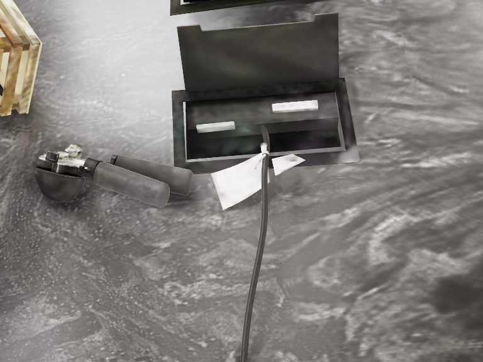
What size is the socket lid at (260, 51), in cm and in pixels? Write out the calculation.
Physical size ≈ 19.7 cm
Endpoints: (181, 58), (338, 45)
Apparent size = √((338 - 181)² + (58 - 45)²) = 158 px
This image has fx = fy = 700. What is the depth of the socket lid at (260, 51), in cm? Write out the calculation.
Distance from the camera = focal length × physical size / apparent size = 700 × 19.7 / 158 = 87.3 cm
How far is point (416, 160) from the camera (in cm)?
82.4
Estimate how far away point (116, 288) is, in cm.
77.0
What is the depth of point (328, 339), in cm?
72.6
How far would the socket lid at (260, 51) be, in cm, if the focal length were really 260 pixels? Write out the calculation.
Distance from the camera = focal length × physical size / apparent size = 260 × 19.7 / 158 = 32.4 cm
